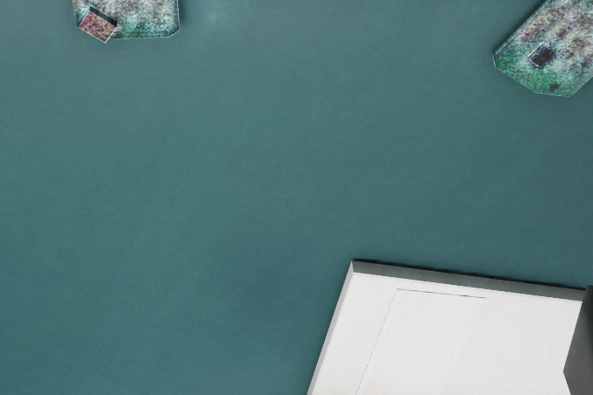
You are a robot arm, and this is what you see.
Q1. From the wrist camera view, how far is the green board seen at (553, 51) from the fingertips? (in centimetres)
A1. about 14.4 centimeters

Q2. The spot at pixel (235, 36) — how far ahead of the fingertips along the approach axis? (in centimetres)
A2. about 12.1 centimeters

